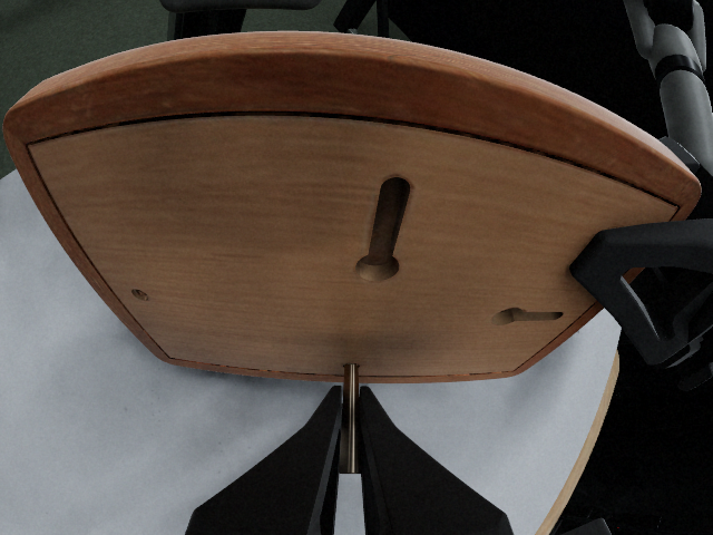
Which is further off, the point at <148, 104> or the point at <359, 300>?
The point at <359, 300>
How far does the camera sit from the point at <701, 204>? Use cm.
Approx. 6.3 cm
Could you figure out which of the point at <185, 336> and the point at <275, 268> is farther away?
The point at <185, 336>
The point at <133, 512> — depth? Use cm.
Approx. 9.1 cm
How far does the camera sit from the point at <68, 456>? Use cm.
Approx. 8.4 cm
